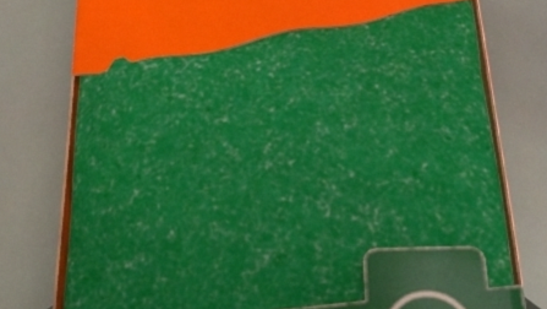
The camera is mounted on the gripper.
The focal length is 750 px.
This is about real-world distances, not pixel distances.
Checking: how far is pixel (40, 247) from pixel (279, 191)?
Answer: 7.4 centimetres
distance from camera to pixel (524, 57)?
Answer: 17.9 centimetres
When you look at this photo, can you tell me which of the two, pixel (40, 247) or pixel (165, 231), is positioned farther away from the camera that took it?
Answer: Pixel (40, 247)
